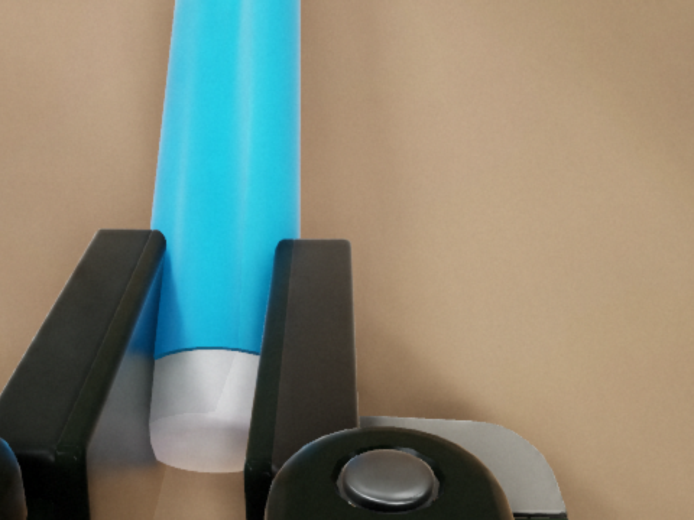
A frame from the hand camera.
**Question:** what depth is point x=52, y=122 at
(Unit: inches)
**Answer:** Approx. 5.1 in

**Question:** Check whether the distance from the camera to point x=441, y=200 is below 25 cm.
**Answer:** Yes

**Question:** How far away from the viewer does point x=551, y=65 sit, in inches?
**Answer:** Approx. 5.4 in

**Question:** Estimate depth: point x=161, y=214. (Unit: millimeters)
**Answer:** Approx. 83 mm

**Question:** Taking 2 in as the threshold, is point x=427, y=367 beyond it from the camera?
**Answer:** Yes

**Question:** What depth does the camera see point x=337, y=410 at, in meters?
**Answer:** Approx. 0.056 m

